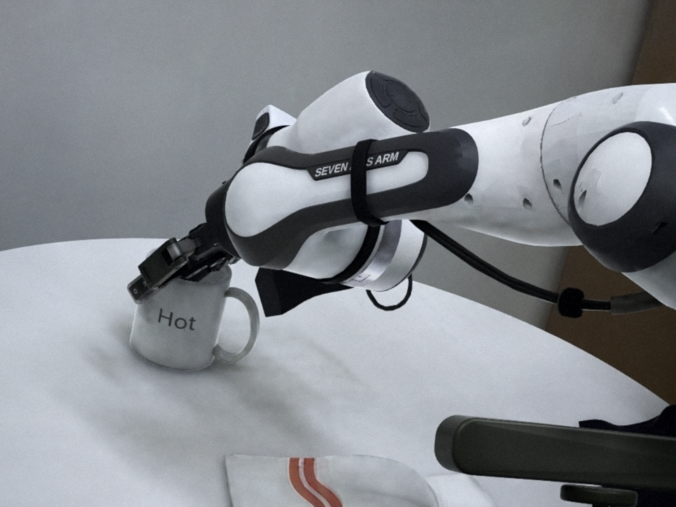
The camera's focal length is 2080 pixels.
**Of the spot at pixel column 591, row 99 and the white mug at column 193, row 330, which lies nearer to the camera?
1) the white mug at column 193, row 330
2) the spot at pixel column 591, row 99**
2

**Of the spot at pixel column 451, row 310 and the spot at pixel column 329, row 155, which lies nearer to the camera?
1) the spot at pixel column 329, row 155
2) the spot at pixel column 451, row 310**
1

**Of the spot at pixel column 622, row 410 and the spot at pixel column 272, row 311, which lies nearer to the camera?
1) the spot at pixel column 272, row 311
2) the spot at pixel column 622, row 410**
1

